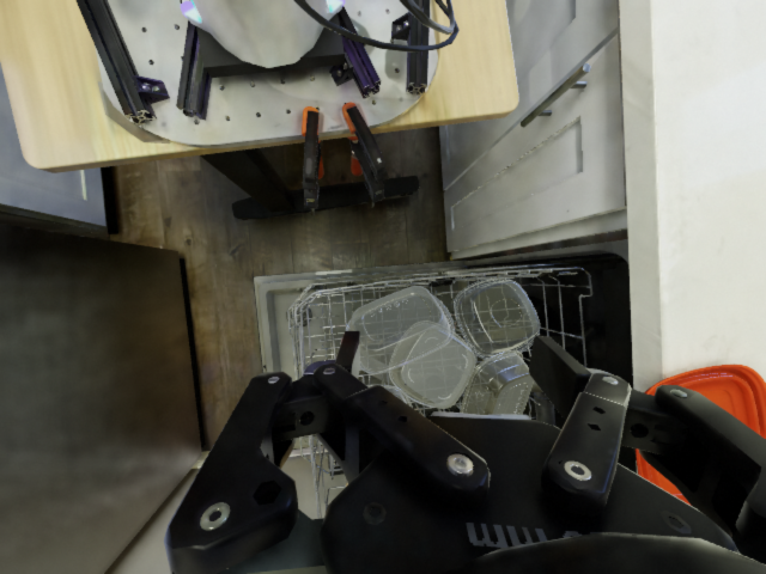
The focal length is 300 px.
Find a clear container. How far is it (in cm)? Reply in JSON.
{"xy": [445, 367], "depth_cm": 60.9}
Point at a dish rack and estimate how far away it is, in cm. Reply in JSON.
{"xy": [534, 274], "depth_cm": 58.2}
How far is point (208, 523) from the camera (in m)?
0.058
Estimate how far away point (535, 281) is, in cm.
114.2
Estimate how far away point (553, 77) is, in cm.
50.6
